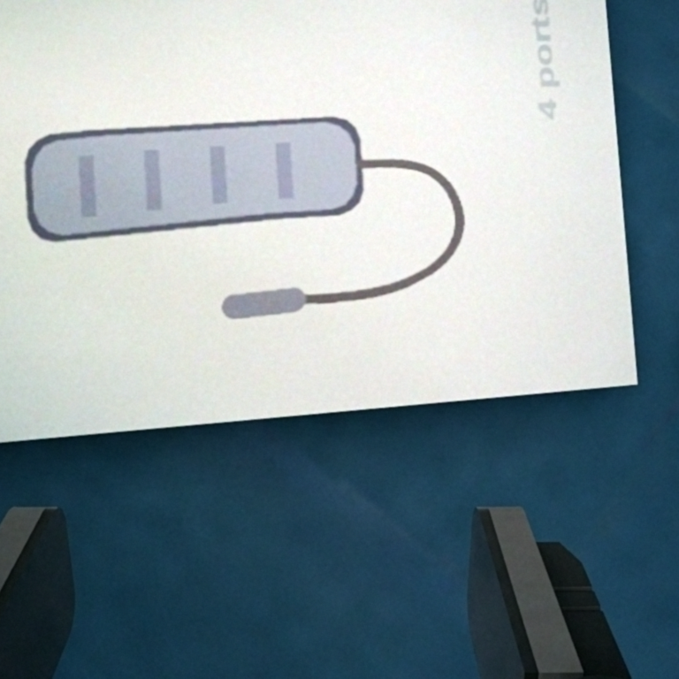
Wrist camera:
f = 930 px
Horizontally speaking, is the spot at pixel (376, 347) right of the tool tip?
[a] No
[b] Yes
[b]

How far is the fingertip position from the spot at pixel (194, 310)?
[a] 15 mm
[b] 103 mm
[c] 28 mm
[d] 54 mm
[b]

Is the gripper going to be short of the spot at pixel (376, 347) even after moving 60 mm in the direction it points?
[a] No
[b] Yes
[b]

